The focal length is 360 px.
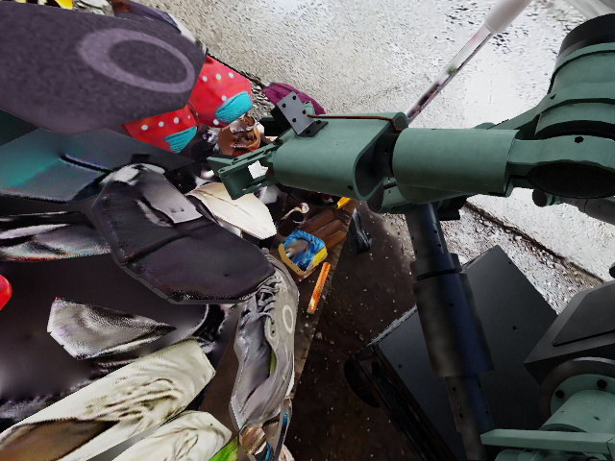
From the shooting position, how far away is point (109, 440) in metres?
0.39

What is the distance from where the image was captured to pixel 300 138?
0.34m

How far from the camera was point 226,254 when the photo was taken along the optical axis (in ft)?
1.71

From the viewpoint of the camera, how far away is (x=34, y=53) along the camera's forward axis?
1.315 ft

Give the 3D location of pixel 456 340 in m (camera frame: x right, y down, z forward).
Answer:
(0.178, 0.131, 0.433)

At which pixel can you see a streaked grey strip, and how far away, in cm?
(67, 229), 45.0 cm

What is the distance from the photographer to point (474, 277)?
3.065ft

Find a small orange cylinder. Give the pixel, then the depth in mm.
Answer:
[313,300], 669 mm

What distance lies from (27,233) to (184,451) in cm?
31.7

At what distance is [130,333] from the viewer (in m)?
0.45

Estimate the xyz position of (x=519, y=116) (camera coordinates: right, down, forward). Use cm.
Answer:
(15.4, -8.3, 26.5)

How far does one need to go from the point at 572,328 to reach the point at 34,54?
0.88 metres

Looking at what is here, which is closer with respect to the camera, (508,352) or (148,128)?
(148,128)

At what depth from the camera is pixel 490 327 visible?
0.87m

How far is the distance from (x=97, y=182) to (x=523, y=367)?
3.102ft

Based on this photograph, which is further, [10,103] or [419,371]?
[419,371]

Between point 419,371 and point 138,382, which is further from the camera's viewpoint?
point 419,371

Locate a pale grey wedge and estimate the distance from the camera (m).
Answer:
[66, 324], 0.430 m

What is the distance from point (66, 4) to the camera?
0.49 meters

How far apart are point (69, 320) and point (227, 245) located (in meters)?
0.21
